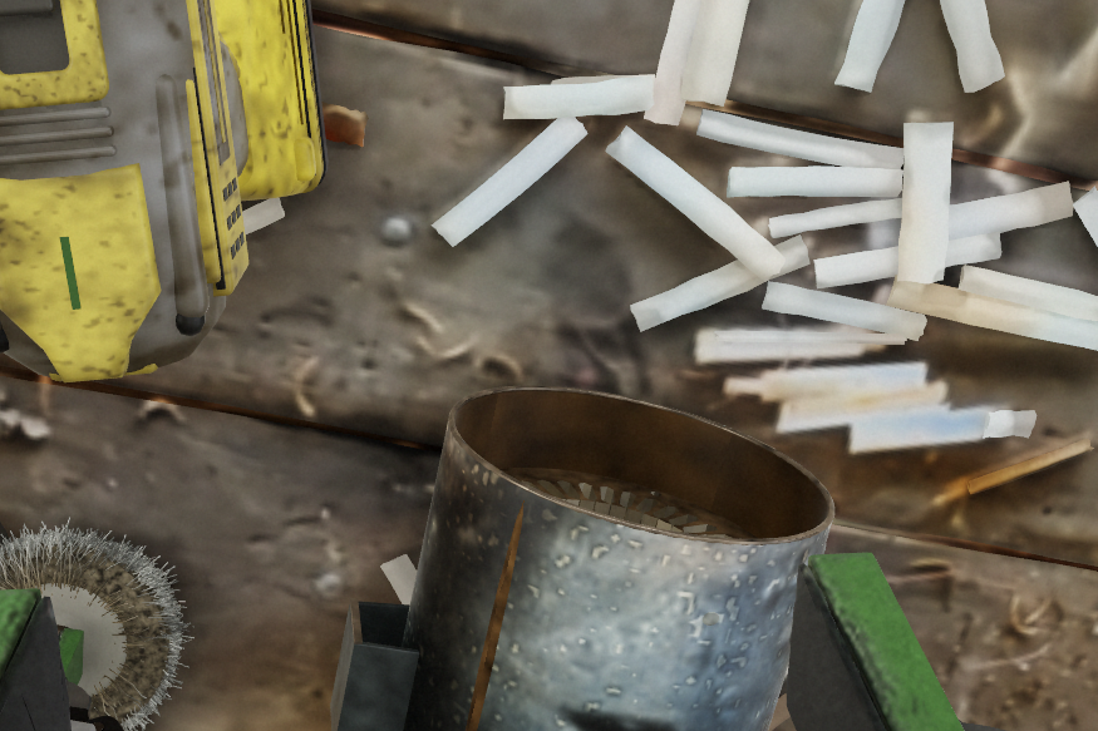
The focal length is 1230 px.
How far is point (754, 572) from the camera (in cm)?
36.7
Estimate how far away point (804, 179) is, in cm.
45.8
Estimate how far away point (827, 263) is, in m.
0.470
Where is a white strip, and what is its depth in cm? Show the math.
Position in the image: (919, 193)
Edge pixels: (921, 283), (928, 123)
Apparent size = √((928 - 921)² + (283 - 123)²) = 160 px
Actual size ≈ 6.0 cm
Depth = focal length × actual size / apparent size = 1230 × 6.0 / 160 = 46.1 cm
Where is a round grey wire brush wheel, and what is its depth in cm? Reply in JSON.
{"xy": [133, 660], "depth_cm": 49.6}
